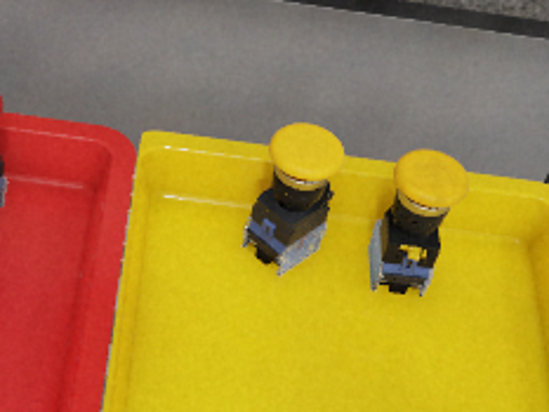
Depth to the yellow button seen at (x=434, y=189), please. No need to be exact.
Approx. 60 cm.

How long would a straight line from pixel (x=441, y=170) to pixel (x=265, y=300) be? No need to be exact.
Approx. 11 cm.

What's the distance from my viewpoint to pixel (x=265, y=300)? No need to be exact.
Approx. 63 cm.

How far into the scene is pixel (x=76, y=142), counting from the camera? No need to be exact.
Approx. 65 cm.

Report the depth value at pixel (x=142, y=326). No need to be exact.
Approx. 61 cm.

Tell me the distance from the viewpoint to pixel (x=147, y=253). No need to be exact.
Approx. 64 cm.

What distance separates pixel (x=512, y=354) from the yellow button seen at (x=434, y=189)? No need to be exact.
Approx. 10 cm.

